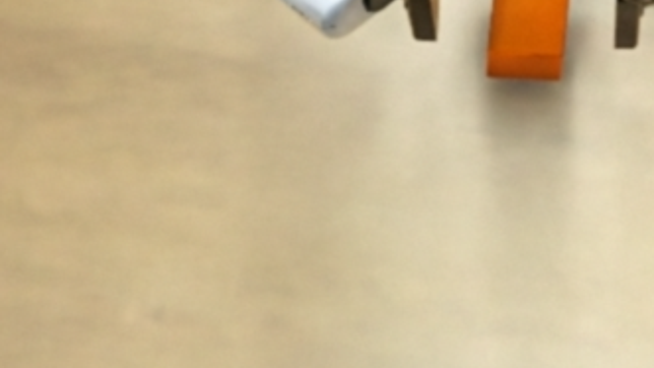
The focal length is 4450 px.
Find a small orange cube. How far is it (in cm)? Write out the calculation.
Pixel: (524, 40)
Endpoints: (488, 29), (565, 34)
Apparent size = sqrt((565 - 488)^2 + (34 - 29)^2) = 77 px
Actual size: about 2.0 cm
Depth = focal length * actual size / apparent size = 4450 * 2.0 / 77 = 115.6 cm
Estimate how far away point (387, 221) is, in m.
1.189
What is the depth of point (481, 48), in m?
1.208
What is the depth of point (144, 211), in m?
1.187
